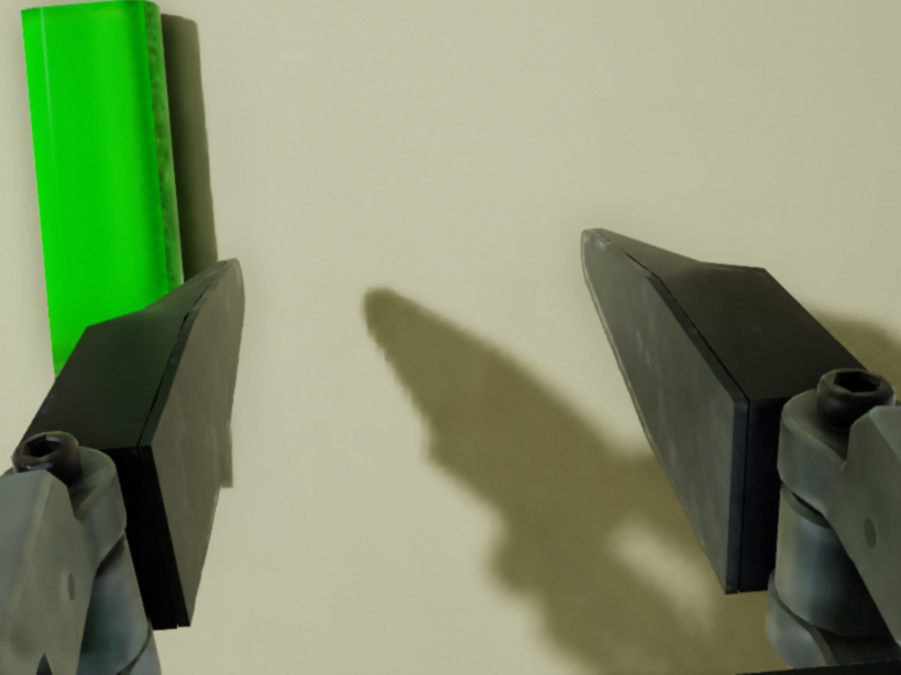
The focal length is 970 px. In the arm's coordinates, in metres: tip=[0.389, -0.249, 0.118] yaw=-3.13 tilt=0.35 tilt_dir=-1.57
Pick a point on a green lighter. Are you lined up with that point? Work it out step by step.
Green lighter: pixel (120, 95)
Spot straight below the gripper: (405, 254)
Gap right in the picture ≈ -0.045 m
Gap up in the picture ≈ 0.032 m
Picture right, in the arm's axes = (cos(yaw), sin(yaw)) = (cos(-3.13), sin(-3.13)) = (-1.000, -0.012)
Picture up, in the arm's axes = (-sin(yaw), cos(yaw)) = (0.012, -1.000)
Move = gap right × picture right + gap up × picture up = -0.045 × (-1.000, -0.012) + 0.032 × (0.012, -1.000) = (0.045, -0.031) m
Goal = tip + move = (0.389, -0.249) + (0.045, -0.031) = (0.434, -0.280) m
Distance to move = √(0.045² + (-0.031)²) = 0.055 m
Lined up (within 0.02 m)? 0.055 ≥ 0.02, so no
